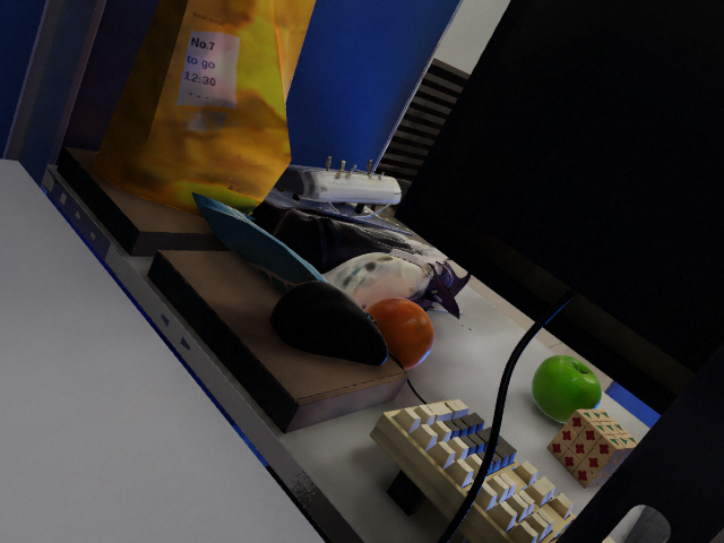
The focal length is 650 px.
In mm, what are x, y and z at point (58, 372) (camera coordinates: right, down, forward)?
(-221, 74, 464)

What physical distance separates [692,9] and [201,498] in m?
0.451

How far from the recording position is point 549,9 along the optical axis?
1.647ft

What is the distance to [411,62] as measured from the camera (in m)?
1.086

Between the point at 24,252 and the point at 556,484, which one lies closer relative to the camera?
the point at 24,252

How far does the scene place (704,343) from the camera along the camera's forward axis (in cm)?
42.7

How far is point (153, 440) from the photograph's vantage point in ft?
1.483

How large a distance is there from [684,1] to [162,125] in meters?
0.488

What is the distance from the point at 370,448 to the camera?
1.858ft

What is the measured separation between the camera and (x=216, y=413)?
0.509 m

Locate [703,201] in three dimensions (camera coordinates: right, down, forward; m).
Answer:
(0.219, -0.045, 0.424)

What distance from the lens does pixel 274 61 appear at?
27.53 inches

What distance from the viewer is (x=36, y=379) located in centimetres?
44.8

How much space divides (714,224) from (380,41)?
697 millimetres

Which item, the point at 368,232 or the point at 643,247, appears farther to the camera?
the point at 368,232

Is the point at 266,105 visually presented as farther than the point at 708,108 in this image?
Yes

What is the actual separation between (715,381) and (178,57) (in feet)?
1.786
